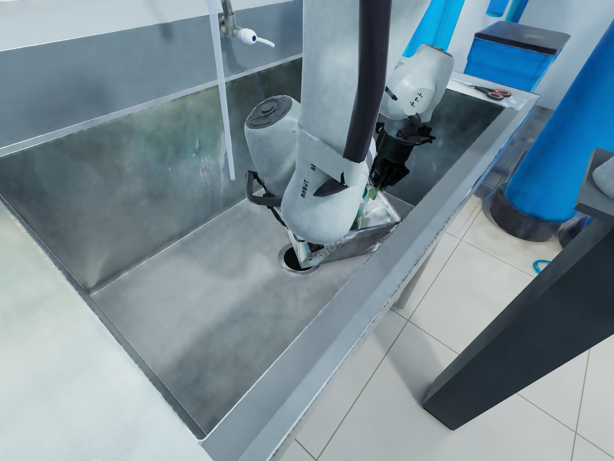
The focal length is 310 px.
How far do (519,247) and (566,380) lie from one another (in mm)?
686

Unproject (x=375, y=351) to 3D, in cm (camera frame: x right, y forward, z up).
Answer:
(26.6, 120.2, -46.8)

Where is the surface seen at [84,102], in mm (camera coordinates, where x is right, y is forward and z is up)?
(-369, 516, 212)

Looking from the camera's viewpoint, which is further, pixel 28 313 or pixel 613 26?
pixel 613 26

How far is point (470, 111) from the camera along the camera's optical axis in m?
0.726

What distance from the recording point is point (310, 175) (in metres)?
0.317

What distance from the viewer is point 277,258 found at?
0.791 metres

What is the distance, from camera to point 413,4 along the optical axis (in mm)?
220

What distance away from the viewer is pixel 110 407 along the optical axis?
0.236m

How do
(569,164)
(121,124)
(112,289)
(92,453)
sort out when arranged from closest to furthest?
1. (92,453)
2. (121,124)
3. (112,289)
4. (569,164)

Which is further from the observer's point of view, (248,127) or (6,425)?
(248,127)

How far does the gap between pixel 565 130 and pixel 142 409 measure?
1799mm

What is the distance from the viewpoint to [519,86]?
1.425 meters

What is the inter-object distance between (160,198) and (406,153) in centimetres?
56.9

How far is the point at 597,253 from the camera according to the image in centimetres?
47.5

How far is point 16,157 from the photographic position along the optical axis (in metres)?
0.466

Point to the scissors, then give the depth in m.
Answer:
[488,93], 0.706 m

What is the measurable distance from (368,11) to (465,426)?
1.268 m
